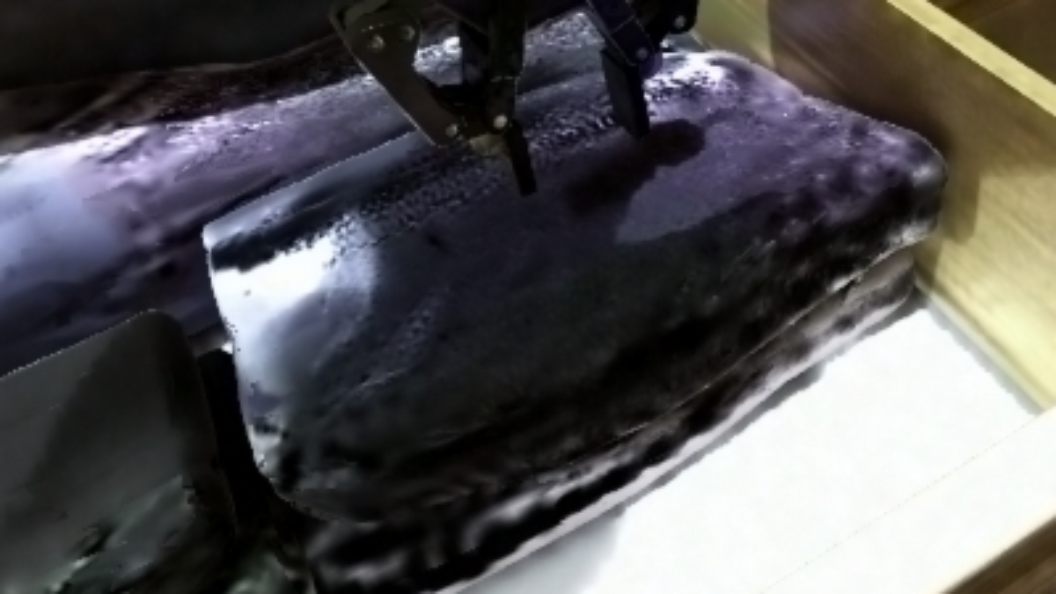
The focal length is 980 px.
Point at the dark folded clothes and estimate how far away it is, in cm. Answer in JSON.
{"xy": [460, 341], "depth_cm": 38.1}
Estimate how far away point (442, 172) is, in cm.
44.4
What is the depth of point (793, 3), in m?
0.458
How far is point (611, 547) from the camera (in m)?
0.392
